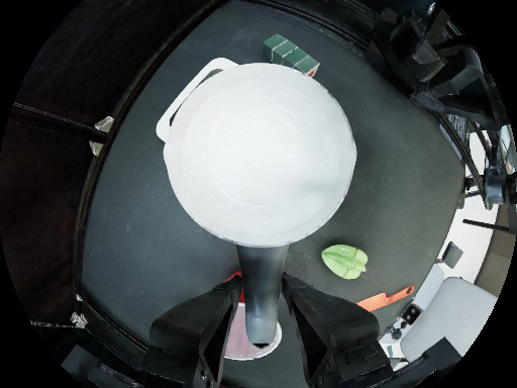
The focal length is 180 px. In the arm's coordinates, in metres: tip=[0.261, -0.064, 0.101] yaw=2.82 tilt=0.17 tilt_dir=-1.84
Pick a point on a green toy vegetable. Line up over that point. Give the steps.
Green toy vegetable: pixel (337, 265)
Spot straight below the gripper: (261, 231)
Gap right in the picture: about 0.113 m
Gap up in the picture: about -0.048 m
Picture right, in the arm's axes = (cos(yaw), sin(yaw)) = (cos(2.82), sin(2.82)) = (-0.949, 0.316)
Picture up, in the arm's axes = (-sin(yaw), cos(yaw)) = (-0.316, -0.949)
Move = gap right * picture right + gap up * picture up = 0.113 * (-0.949, 0.316) + (-0.048) * (-0.316, -0.949) = (-0.092, 0.081) m
Target = tip + move = (0.261, -0.064) + (-0.092, 0.081) = (0.169, 0.017) m
Length of the move = sqrt((-0.092)^2 + 0.081^2) = 0.123 m
Lined up already (within 0.02 m)? 0.123 >= 0.02, so no
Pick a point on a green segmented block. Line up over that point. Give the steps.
Green segmented block: pixel (297, 56)
Spot straight below the gripper: (261, 231)
Gap right in the picture: about 0.054 m
Gap up in the picture: about 0.265 m
Picture right, in the arm's axes = (cos(yaw), sin(yaw)) = (cos(2.82), sin(2.82)) = (-0.949, 0.316)
Picture up, in the arm's axes = (-sin(yaw), cos(yaw)) = (-0.316, -0.949)
Move = gap right * picture right + gap up * picture up = 0.054 * (-0.949, 0.316) + 0.265 * (-0.316, -0.949) = (-0.135, -0.234) m
Target = tip + move = (0.261, -0.064) + (-0.135, -0.234) = (0.126, -0.298) m
Length of the move = sqrt((-0.135)^2 + (-0.234)^2) = 0.270 m
Lined up already (within 0.02 m)? 0.270 >= 0.02, so no
